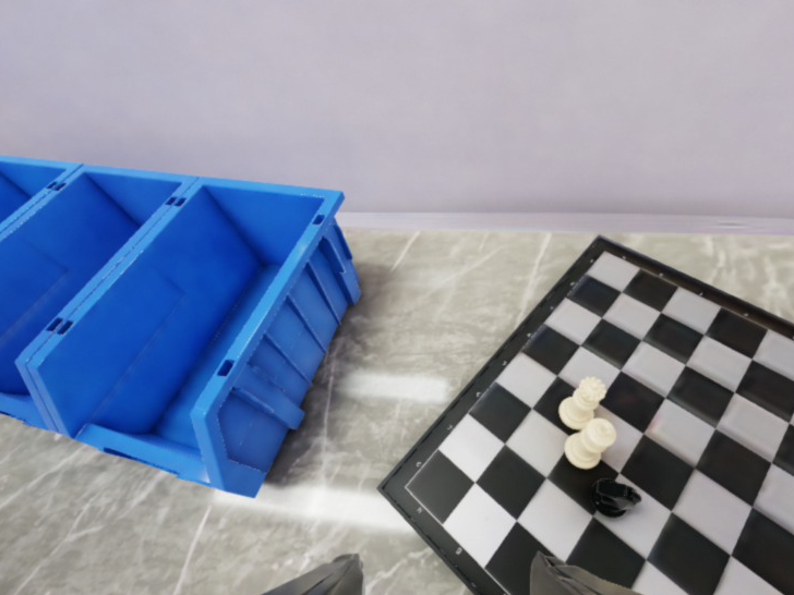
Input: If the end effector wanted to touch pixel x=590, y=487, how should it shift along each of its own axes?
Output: The fingertips will meet pixel x=590, y=487 after a gripper-frame move of 10.6 centimetres to the right, 12.2 centimetres down and 14.8 centimetres forward.
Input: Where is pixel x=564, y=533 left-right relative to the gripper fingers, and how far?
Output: Estimate: 8.3 centimetres to the right.
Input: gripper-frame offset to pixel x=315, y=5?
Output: Move the gripper 9.4 centimetres to the left, 21.3 centimetres up and 28.4 centimetres forward.
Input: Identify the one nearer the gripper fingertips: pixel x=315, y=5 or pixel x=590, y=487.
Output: pixel x=590, y=487
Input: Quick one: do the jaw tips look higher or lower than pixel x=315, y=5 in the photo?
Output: In the photo, the jaw tips appear lower than pixel x=315, y=5.
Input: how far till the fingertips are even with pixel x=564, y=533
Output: Roughly 12.8 centimetres ahead of the tips.
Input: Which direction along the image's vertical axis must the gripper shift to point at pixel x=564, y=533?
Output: Down.
